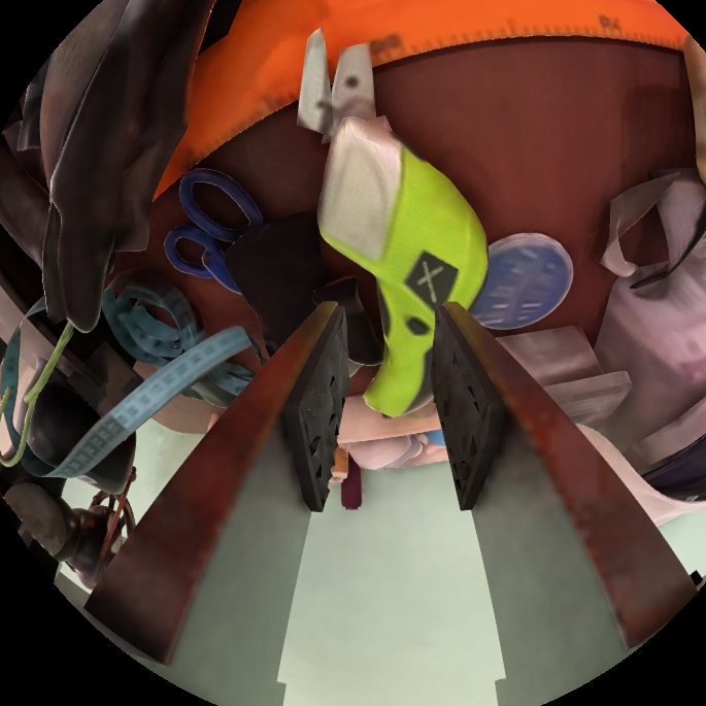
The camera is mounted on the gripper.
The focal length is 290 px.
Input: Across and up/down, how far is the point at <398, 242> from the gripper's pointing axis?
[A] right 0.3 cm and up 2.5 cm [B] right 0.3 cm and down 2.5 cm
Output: A
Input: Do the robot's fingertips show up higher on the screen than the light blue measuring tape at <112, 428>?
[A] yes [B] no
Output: A
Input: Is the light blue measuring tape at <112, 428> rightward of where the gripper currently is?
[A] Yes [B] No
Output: B
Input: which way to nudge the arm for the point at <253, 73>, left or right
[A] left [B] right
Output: A
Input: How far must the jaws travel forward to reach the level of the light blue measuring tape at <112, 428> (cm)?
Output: 0.8 cm
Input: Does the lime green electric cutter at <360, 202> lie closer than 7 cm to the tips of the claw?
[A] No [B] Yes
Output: B
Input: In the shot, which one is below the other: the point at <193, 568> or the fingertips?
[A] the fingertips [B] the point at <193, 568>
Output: B
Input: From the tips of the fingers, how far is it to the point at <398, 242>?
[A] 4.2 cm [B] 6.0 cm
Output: A
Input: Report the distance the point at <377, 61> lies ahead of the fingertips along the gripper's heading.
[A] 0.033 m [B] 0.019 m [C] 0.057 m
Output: A
